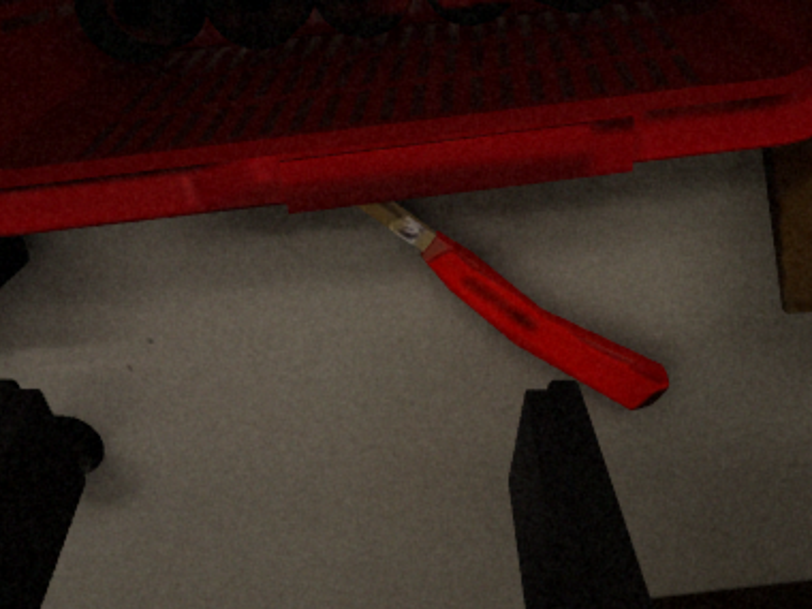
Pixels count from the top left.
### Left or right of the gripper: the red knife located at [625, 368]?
Pretty sure it's right.

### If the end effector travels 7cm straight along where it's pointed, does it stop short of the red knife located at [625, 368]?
yep

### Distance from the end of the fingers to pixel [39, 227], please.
approx 9.9cm

